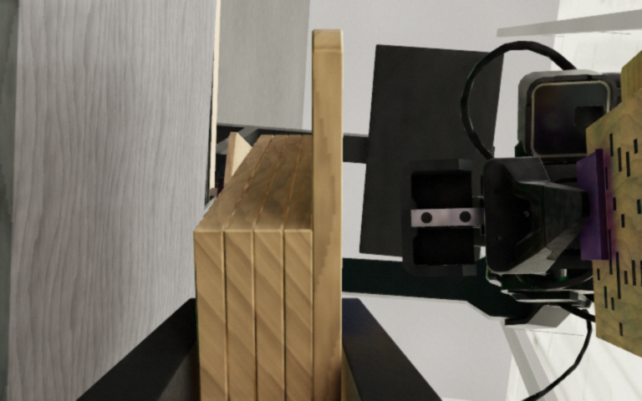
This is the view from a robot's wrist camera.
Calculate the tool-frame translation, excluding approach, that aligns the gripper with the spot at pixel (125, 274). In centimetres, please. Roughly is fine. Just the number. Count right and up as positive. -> -5, -4
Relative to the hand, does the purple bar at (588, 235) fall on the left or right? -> right
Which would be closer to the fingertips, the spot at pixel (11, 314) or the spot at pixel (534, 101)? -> spot at pixel (11, 314)
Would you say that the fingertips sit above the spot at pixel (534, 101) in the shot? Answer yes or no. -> No.
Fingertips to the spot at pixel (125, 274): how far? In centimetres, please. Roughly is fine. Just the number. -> 10
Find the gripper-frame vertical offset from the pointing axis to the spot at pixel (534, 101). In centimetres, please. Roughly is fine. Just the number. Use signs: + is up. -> -6
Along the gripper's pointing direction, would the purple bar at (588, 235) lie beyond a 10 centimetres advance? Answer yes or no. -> Yes.
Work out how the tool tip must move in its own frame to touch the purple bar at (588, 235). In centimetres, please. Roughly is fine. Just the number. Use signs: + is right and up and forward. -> 12, -8, 17
